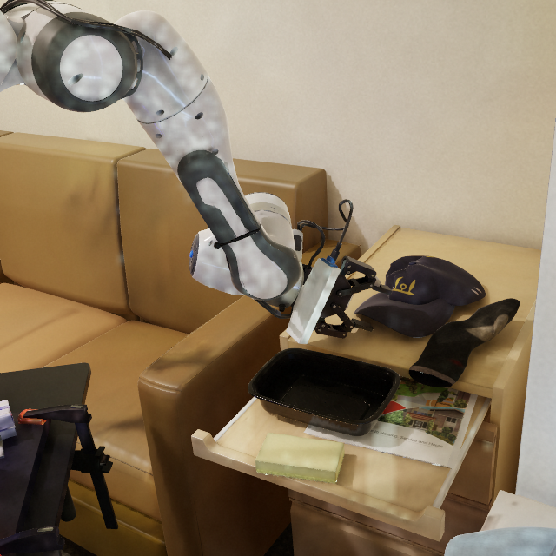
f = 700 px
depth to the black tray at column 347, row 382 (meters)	1.2
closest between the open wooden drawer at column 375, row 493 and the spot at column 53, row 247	open wooden drawer at column 375, row 493
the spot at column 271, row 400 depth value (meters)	1.1
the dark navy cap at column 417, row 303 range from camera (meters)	1.3
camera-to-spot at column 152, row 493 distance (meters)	1.4
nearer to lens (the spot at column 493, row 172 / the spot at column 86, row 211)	spot at column 493, row 172
